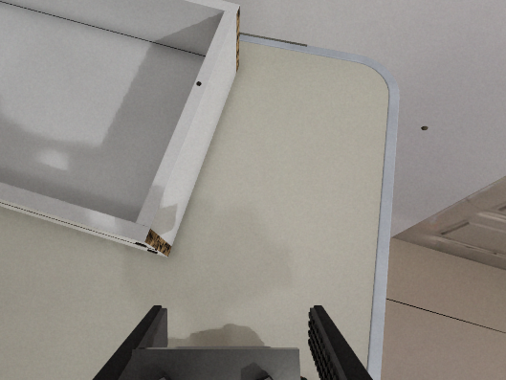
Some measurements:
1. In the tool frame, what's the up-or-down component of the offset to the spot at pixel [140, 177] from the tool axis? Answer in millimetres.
up 70
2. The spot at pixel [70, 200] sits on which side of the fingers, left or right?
left
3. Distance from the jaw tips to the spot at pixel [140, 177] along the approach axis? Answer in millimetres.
127
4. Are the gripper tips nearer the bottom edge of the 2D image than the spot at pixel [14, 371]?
no
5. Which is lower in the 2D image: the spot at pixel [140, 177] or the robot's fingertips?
the robot's fingertips
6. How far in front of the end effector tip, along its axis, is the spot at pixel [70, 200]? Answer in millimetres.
116
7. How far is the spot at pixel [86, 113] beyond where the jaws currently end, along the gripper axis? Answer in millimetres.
152
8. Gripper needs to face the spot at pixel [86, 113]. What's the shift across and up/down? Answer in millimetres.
left 155, up 133
